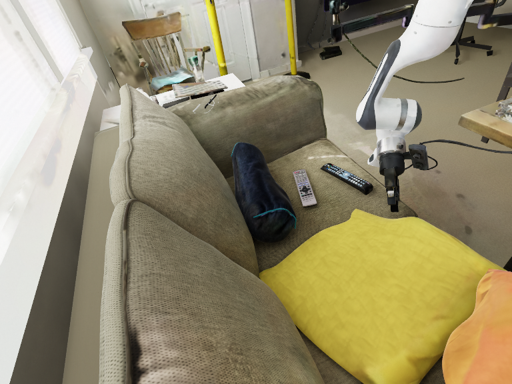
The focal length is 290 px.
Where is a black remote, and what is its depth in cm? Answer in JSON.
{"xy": [347, 177], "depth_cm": 104.0}
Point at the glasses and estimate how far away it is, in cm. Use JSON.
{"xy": [207, 104], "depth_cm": 116.1}
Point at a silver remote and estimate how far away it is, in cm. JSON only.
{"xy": [302, 181], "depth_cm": 108.0}
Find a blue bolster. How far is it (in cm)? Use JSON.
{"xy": [255, 176], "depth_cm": 97.4}
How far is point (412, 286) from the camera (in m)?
0.684
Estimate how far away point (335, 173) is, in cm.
106.6
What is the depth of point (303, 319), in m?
0.694
